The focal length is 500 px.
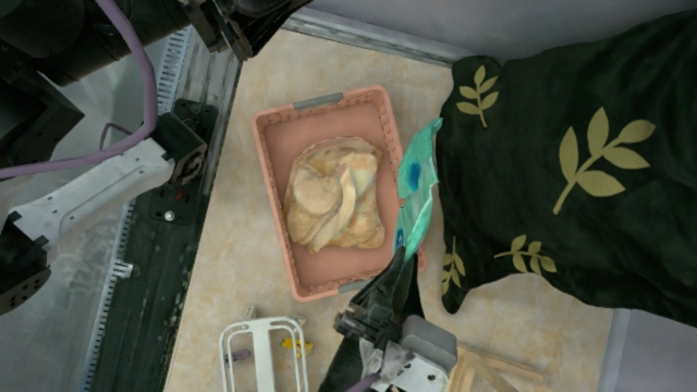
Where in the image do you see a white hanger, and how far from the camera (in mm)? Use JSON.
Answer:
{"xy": [264, 343], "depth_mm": 746}

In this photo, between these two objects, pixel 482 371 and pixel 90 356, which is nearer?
pixel 482 371

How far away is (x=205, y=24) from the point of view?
35.9cm

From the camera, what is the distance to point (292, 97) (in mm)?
829

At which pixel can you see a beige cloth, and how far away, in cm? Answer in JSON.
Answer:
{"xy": [342, 192], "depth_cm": 78.8}

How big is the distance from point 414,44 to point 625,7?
32.5 cm

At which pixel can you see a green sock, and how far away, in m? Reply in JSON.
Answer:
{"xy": [420, 156], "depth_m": 0.530}

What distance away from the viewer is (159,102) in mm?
850

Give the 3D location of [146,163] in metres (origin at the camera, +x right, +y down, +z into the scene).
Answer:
(-0.258, -0.041, 0.638)

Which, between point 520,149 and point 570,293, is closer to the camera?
point 570,293

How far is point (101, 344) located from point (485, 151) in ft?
2.299

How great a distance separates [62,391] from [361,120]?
0.675m

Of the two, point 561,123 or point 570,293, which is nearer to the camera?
point 570,293

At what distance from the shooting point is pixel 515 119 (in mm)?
810

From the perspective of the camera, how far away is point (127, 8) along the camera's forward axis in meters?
0.304

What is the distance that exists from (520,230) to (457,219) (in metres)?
0.119

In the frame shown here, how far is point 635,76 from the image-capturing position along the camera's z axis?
0.611m

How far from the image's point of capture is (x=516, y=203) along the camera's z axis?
2.461 ft

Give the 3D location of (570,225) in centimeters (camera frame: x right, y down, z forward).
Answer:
(29.4, 4.0, 66.1)

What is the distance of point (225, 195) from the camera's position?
2.683 ft
